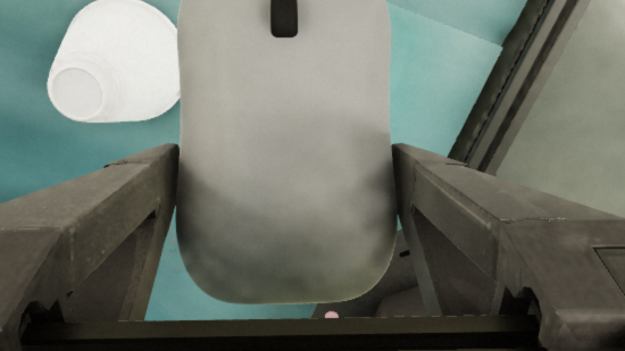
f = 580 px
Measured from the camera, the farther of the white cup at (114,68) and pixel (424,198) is the white cup at (114,68).
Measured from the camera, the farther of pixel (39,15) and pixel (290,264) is pixel (39,15).
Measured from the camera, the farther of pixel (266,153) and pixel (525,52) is pixel (525,52).
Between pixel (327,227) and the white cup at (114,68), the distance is 21.6cm.
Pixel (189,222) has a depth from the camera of 14.7cm.
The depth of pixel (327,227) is 14.2cm.
